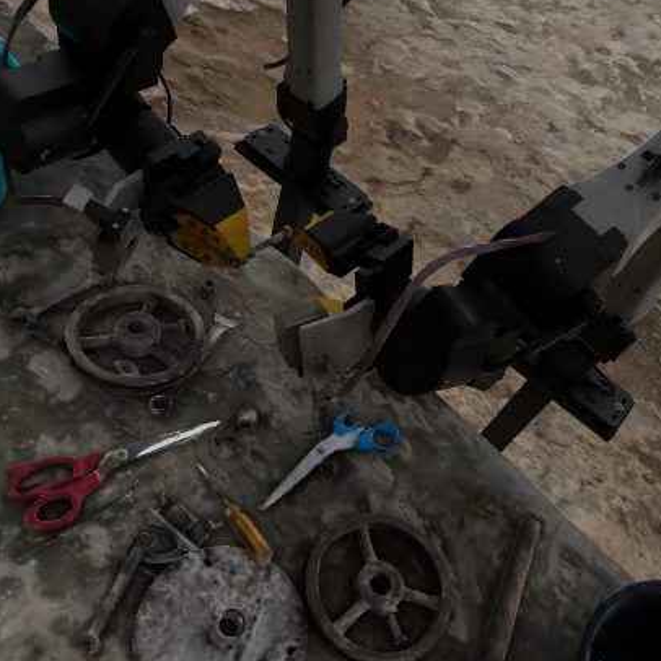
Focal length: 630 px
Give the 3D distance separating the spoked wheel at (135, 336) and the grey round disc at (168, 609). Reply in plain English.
Straight-line distance, the spoked wheel at (135, 336) to the grey round disc at (168, 609): 293 mm.
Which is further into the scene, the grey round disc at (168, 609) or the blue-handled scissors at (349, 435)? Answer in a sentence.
Of the grey round disc at (168, 609) and the blue-handled scissors at (349, 435), the one sitting further away is the blue-handled scissors.
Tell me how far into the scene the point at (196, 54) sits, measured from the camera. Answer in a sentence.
The estimated depth of the point at (196, 54) from the camera is 2163 mm.
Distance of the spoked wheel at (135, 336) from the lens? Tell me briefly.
The spoked wheel at (135, 336) sits 694 mm from the camera.
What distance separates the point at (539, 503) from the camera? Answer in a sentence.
In camera coordinates, the point at (539, 503) has a depth of 719 mm.
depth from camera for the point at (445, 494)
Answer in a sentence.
The point at (445, 494) has a depth from the camera of 695 mm.
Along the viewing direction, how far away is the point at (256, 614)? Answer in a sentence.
The z-distance from the camera to the point at (256, 614) is 559 mm.
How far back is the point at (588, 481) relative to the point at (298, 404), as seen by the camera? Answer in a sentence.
Taking the point at (298, 404) as the reference, the point at (588, 481) is farther away by 574 mm.
